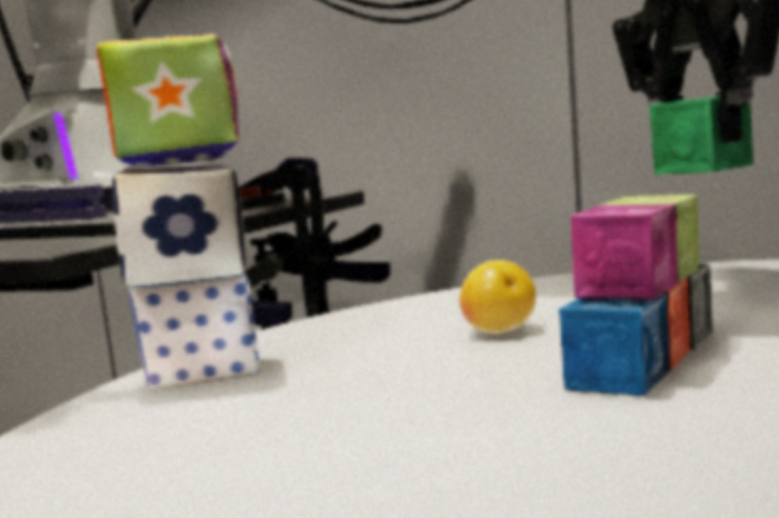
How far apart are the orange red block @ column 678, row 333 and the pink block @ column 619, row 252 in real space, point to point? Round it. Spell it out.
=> Eight centimetres.
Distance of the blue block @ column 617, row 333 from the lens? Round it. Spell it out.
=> Fifty-nine centimetres.
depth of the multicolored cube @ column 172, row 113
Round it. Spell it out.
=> Sixty-four centimetres.
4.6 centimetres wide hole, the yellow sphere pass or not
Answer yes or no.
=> No.
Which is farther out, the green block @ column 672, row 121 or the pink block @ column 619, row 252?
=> The green block.
